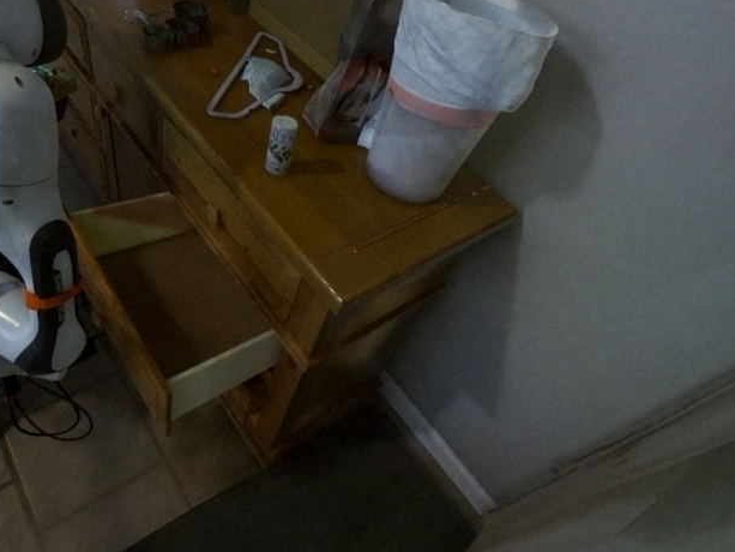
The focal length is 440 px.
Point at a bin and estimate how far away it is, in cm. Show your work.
Position in the image: (408, 156)
Endpoints: (373, 135), (459, 168)
Size in the image = √((459 - 373)² + (168 - 135)²) = 92 px
True size ≈ 16.5 cm
Distance = focal length × true size / size in the image = 440 × 16.5 / 92 = 78.9 cm
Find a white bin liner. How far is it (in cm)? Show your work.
Position in the image: (467, 46)
Endpoints: (398, 25), (534, 81)
Size in the image = √((534 - 398)² + (81 - 25)²) = 147 px
True size ≈ 21.3 cm
Distance = focal length × true size / size in the image = 440 × 21.3 / 147 = 63.8 cm
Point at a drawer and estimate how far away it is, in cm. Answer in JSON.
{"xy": [118, 75], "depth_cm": 109.4}
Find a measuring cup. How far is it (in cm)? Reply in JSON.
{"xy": [188, 40], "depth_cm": 97.1}
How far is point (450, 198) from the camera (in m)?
0.87
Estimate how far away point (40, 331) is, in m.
0.59
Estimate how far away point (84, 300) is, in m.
1.46
